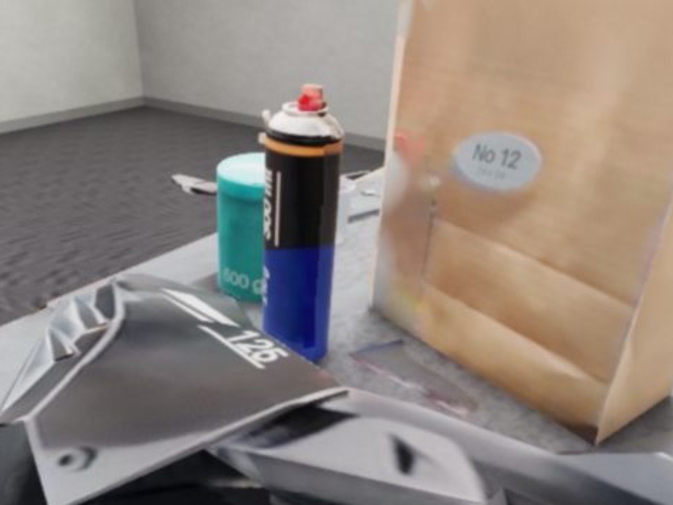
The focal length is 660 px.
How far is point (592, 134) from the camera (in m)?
0.437
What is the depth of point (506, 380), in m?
0.552
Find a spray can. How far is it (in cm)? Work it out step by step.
Position in the image: (295, 203)
Endpoints: (263, 222), (336, 223)
Apparent size = √((336 − 263)² + (223 − 222)²) = 73 px
True size ≈ 5.9 cm
Depth = focal length × true size / apparent size = 660 × 5.9 / 73 = 53.3 cm
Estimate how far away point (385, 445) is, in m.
0.387
